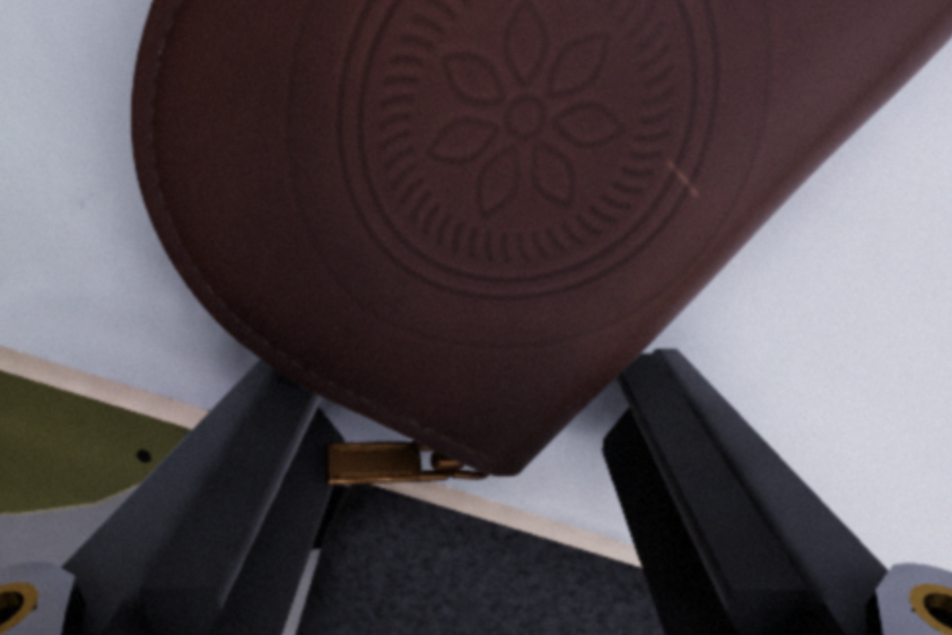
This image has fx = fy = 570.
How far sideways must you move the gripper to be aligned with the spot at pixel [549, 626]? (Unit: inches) Right by 2 in.
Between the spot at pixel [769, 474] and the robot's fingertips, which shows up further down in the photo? The spot at pixel [769, 474].
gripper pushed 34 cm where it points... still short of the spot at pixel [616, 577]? No.
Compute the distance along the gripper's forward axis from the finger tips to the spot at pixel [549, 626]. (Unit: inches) Around 7 in.
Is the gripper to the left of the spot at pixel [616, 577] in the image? Yes.
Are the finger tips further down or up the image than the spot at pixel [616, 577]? Up.
